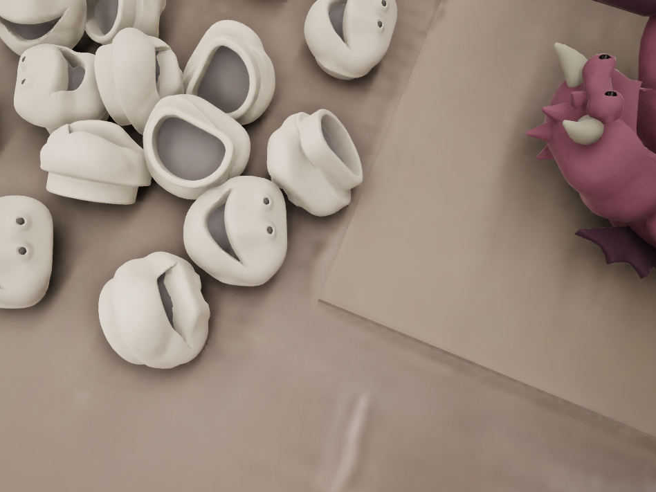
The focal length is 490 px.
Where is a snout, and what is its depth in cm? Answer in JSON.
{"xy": [86, 156], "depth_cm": 10.9}
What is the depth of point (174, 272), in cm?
10.8
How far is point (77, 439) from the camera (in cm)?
11.0
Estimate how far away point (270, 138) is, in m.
0.12
